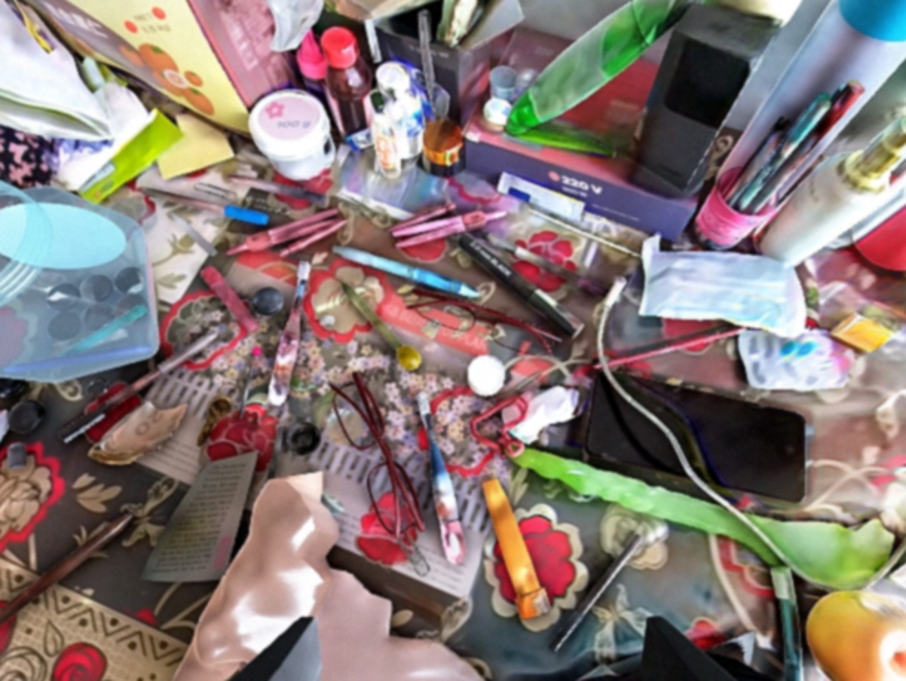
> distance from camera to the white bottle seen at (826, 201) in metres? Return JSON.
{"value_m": 0.383}
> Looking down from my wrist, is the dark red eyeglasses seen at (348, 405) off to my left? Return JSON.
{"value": true}
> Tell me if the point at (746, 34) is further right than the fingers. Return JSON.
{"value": true}
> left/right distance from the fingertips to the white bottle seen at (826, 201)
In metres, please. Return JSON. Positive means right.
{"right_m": 0.261}
